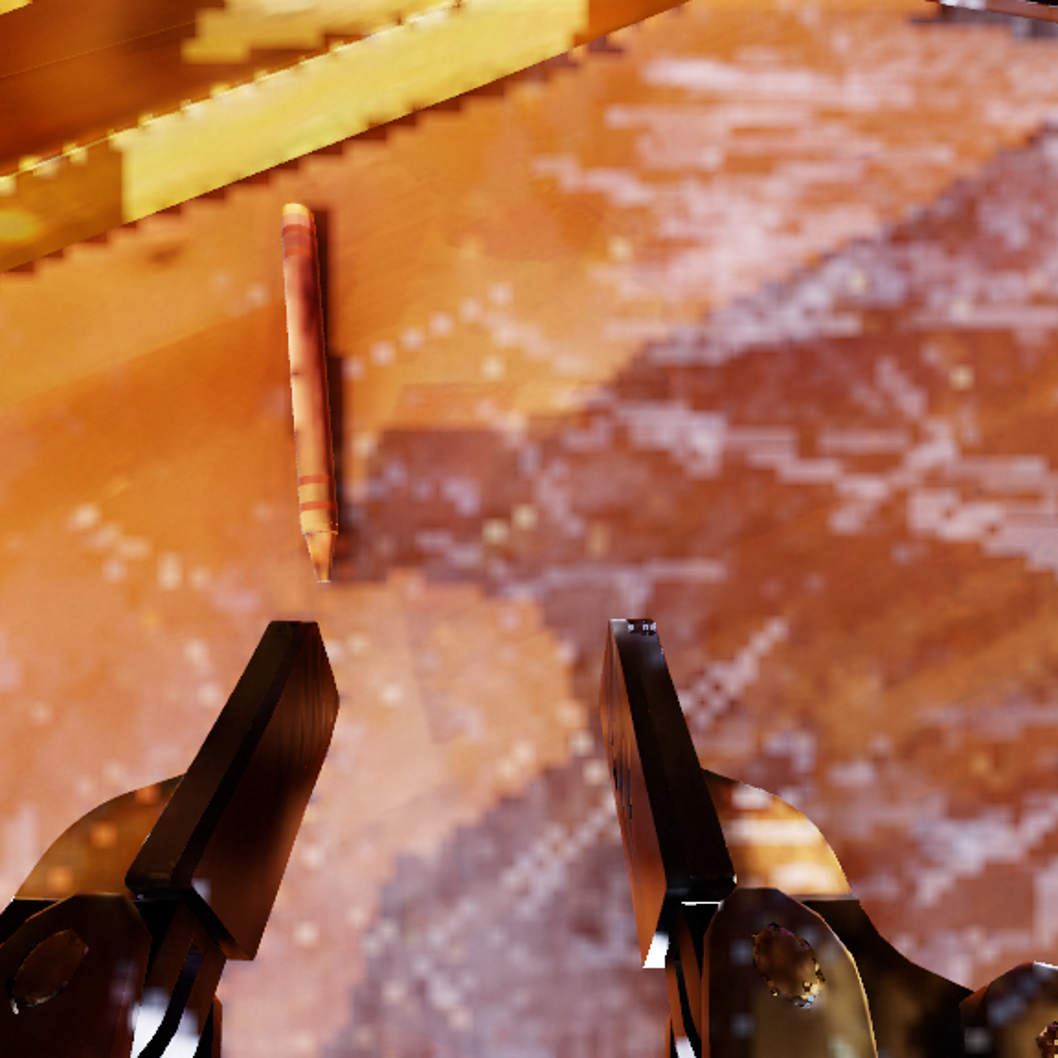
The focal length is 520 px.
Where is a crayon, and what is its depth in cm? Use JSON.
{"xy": [320, 449], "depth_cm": 11.9}
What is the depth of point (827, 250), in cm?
13.2
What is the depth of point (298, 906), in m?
0.114
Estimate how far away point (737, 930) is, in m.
0.044
